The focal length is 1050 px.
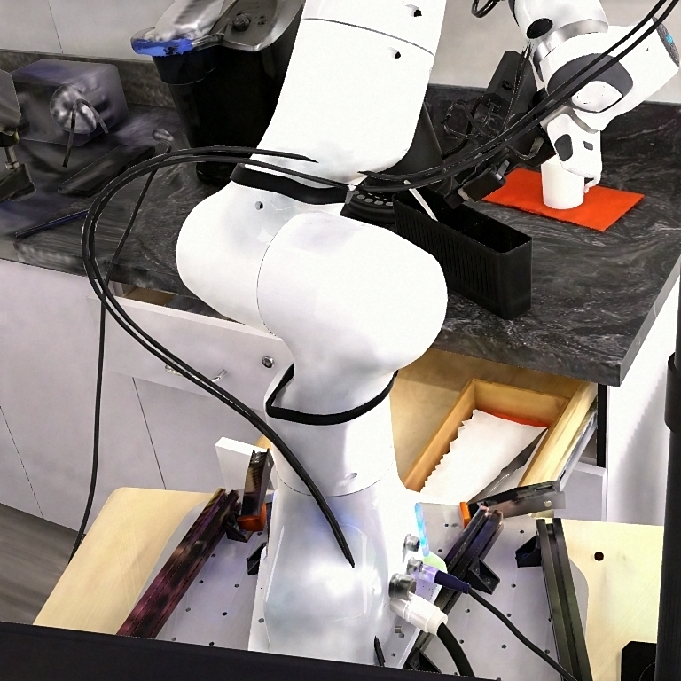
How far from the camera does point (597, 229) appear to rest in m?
1.656

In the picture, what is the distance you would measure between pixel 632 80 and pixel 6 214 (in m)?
1.230

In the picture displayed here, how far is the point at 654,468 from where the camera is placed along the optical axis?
182.7 centimetres

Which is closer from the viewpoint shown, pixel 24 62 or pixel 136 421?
pixel 136 421

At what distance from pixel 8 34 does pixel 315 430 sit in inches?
76.85

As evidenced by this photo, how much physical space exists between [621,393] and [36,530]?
1577 mm

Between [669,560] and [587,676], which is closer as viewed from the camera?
[669,560]

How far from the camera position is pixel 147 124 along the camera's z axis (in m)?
2.271

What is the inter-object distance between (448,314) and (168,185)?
2.394ft

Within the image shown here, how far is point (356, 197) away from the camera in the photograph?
1.794m

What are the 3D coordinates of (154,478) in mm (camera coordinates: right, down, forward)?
(-370, 275, 2094)

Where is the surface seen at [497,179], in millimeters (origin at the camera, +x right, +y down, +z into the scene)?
(202, -208, 1356)

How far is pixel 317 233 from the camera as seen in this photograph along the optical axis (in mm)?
803

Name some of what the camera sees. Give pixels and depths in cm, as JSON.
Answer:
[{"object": "red napkin", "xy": [607, 211], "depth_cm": 169.5}]

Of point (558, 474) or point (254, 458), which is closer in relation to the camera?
point (254, 458)

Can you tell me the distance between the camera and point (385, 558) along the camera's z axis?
936 millimetres

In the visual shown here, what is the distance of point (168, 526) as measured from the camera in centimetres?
118.9

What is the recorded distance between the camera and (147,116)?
2310 millimetres
